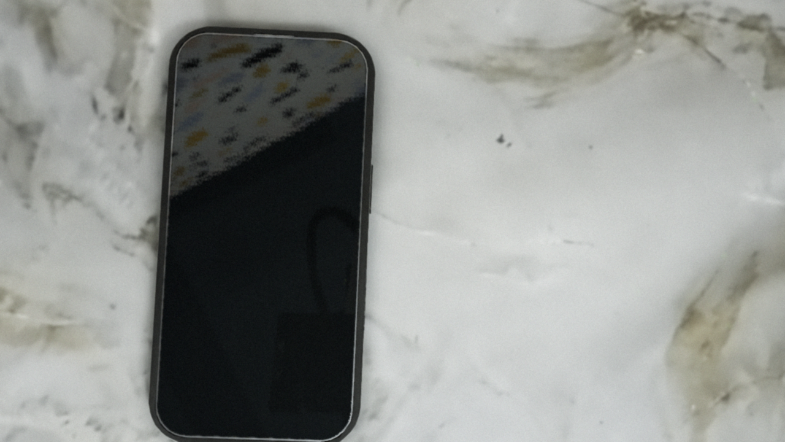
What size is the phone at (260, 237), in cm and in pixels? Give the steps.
Physical span ≈ 14.6 cm
Endpoints: (252, 439), (270, 35)
Apparent span = √((270 - 252)² + (439 - 35)²) = 404 px
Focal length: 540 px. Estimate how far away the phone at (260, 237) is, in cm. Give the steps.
Distance from the camera = focal length × physical span / apparent span = 540 × 14.6 / 404 = 19.5 cm
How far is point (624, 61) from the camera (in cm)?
21.3
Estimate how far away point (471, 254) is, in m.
0.207
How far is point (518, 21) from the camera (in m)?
0.213
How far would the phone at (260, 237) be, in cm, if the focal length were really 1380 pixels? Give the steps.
Distance from the camera = focal length × physical span / apparent span = 1380 × 14.6 / 404 = 49.9 cm
